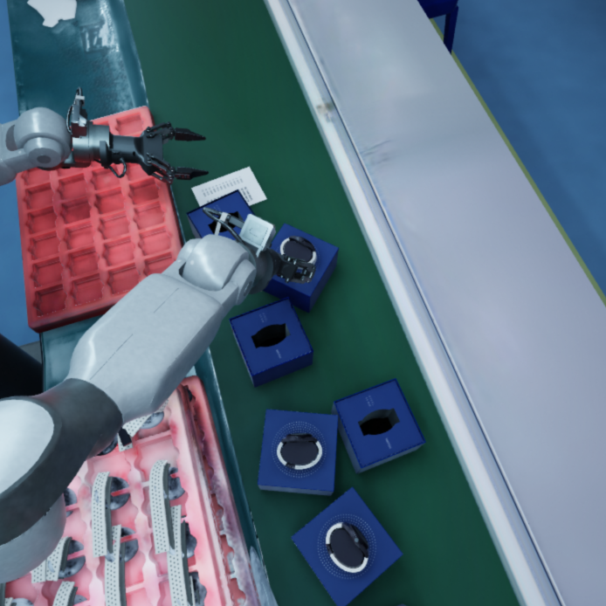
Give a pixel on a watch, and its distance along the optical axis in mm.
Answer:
[106,487], 798 mm

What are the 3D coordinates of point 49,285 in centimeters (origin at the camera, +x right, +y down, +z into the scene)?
(-52.2, -3.7, 107.3)

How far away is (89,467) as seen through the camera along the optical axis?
2.682 ft

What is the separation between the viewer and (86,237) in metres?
1.14

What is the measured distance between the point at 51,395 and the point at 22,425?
49 millimetres

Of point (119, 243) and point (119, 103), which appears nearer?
point (119, 243)

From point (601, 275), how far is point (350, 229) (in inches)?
54.34

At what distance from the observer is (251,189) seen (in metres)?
1.19

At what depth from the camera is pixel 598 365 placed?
40.13 inches

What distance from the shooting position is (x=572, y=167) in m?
2.26

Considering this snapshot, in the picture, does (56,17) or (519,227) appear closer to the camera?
(519,227)

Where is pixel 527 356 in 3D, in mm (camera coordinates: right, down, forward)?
(447, 107, 1025)

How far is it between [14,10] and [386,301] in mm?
1352

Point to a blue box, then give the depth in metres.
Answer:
(269,360), 0.942 metres

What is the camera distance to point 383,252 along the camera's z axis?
1117 mm

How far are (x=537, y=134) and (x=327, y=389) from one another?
191.7cm

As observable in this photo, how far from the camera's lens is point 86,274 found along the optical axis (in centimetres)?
107.7

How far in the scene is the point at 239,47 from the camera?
139.5 centimetres

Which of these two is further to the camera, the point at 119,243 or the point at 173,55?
the point at 173,55
